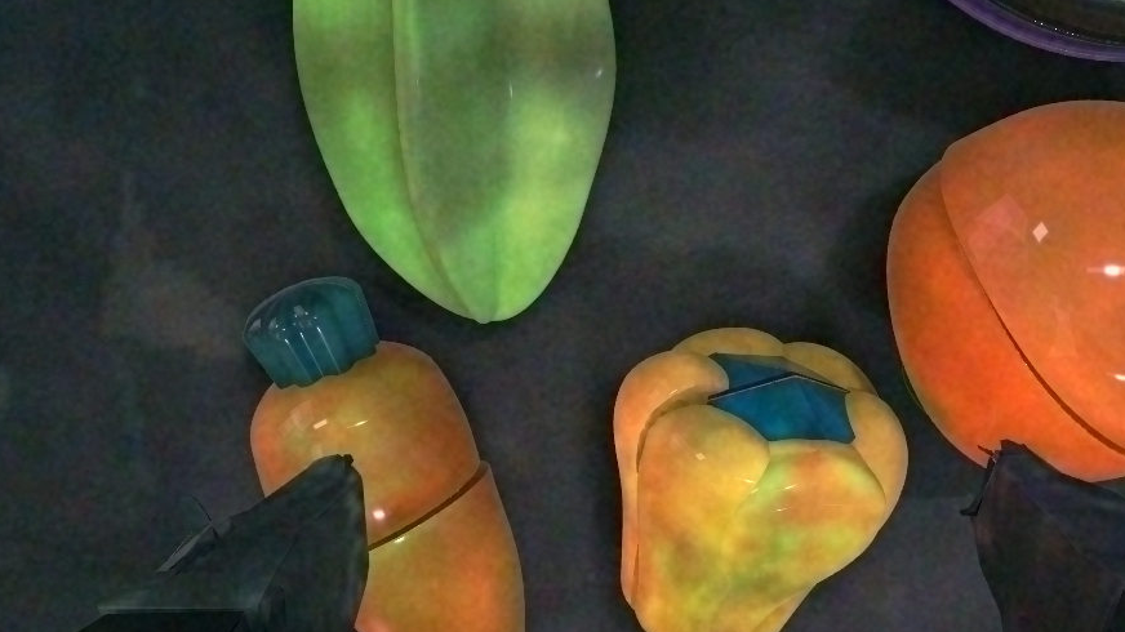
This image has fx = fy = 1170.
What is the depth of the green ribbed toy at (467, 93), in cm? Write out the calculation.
Actual span ≈ 4.9 cm
Edges: (302, 93), (614, 93)
Span in the image = 614 − 302 = 312 px
Distance from the camera = focal length × actual span ÷ span in the image = 1170 × 4.9 ÷ 312 = 18.4 cm
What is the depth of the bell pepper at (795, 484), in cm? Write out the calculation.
Actual span ≈ 4.8 cm
Edges: (621, 492), (904, 480)
Span in the image = √((904 − 621)² + (492 − 480)²) = 283 px
Distance from the camera = focal length × actual span ÷ span in the image = 1170 × 4.8 ÷ 283 = 19.8 cm
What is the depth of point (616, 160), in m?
0.213
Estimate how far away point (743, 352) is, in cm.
20.2
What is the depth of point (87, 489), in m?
0.234
